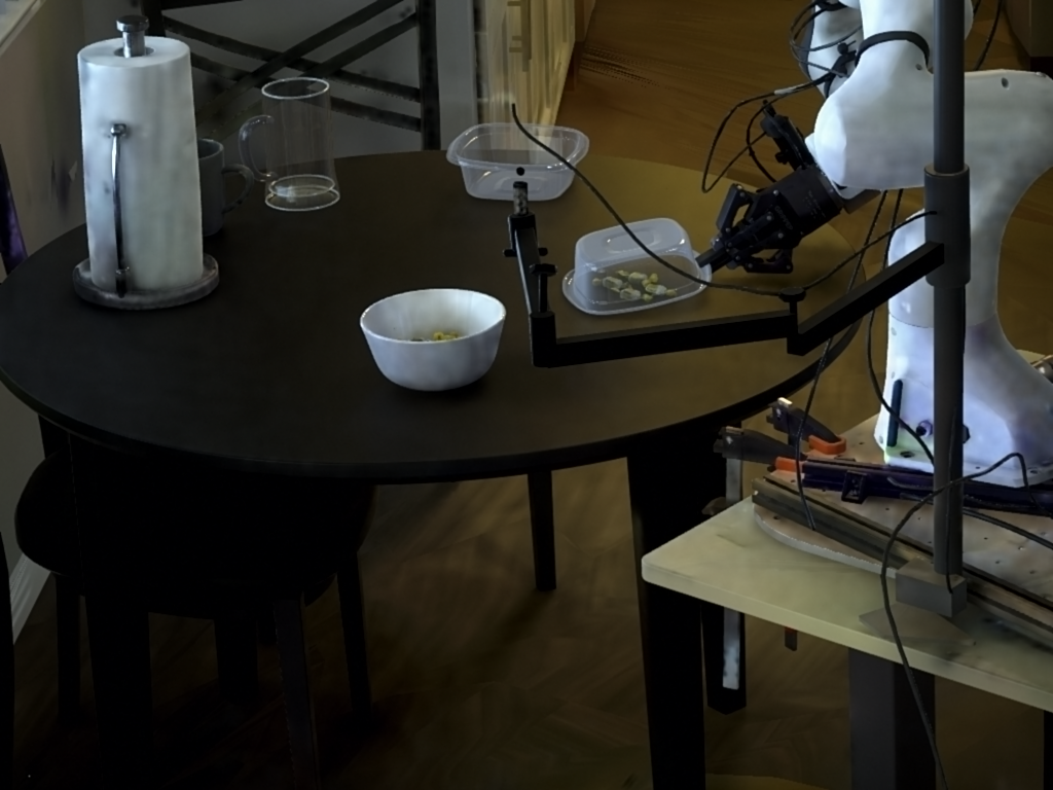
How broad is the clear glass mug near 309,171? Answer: around 0.13 m
